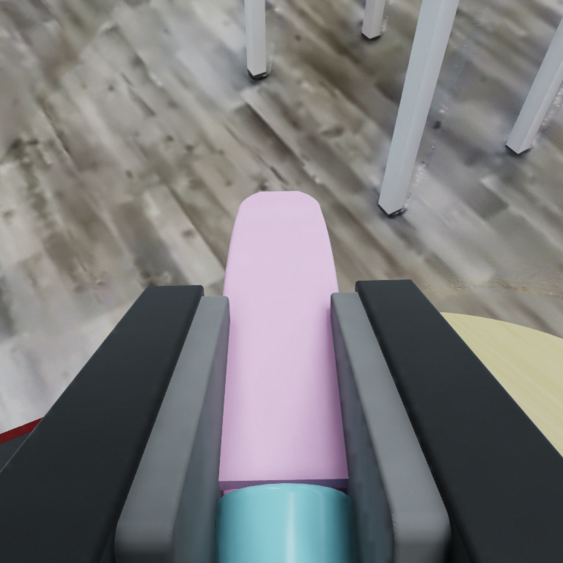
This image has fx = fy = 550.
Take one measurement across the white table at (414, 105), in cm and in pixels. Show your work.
Physical size ≈ 6.7 cm
Opposite edges: (400, 101), (428, 109)
Size in pixels = √((428 − 400)² + (109 − 101)²) = 29 px
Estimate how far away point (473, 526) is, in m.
0.027
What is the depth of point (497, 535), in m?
0.026
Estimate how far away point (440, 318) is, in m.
0.052
